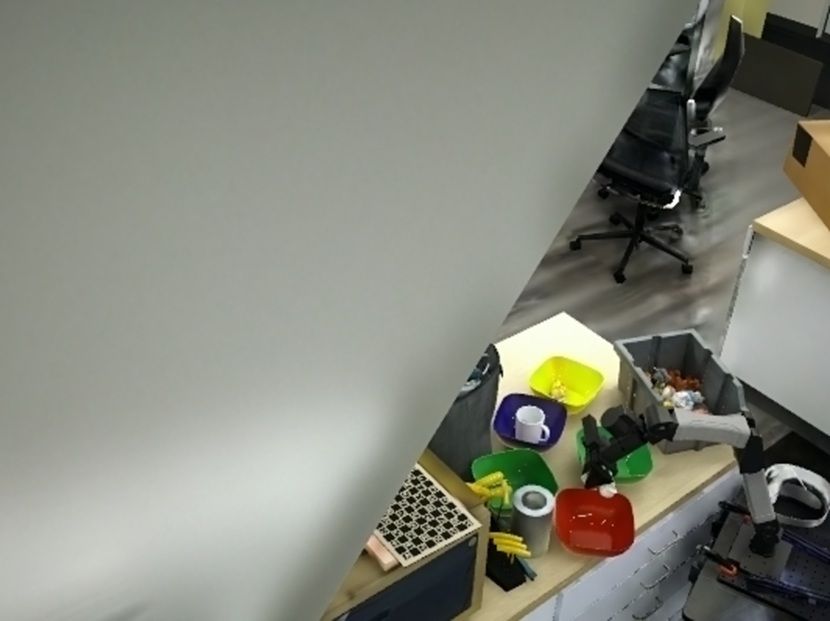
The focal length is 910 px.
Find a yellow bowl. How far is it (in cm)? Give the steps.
Pixel: (576, 400)
Endpoints: (537, 367), (593, 397)
Apparent span = √((593 - 537)² + (397 - 367)²) = 64 px
Actual span ≈ 18.9 cm
Depth = focal length × actual span / apparent span = 910 × 18.9 / 64 = 268.7 cm
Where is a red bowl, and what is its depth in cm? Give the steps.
Pixel: (598, 534)
Endpoints: (555, 522), (633, 522)
Apparent span = 633 - 555 = 78 px
Actual span ≈ 19.4 cm
Depth = focal length × actual span / apparent span = 910 × 19.4 / 78 = 226.3 cm
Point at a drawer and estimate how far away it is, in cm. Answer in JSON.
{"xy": [598, 578], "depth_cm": 233.2}
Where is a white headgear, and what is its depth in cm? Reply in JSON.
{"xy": [788, 481], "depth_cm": 257.3}
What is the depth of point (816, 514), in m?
2.559
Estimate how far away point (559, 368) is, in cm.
280.9
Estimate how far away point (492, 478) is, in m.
2.180
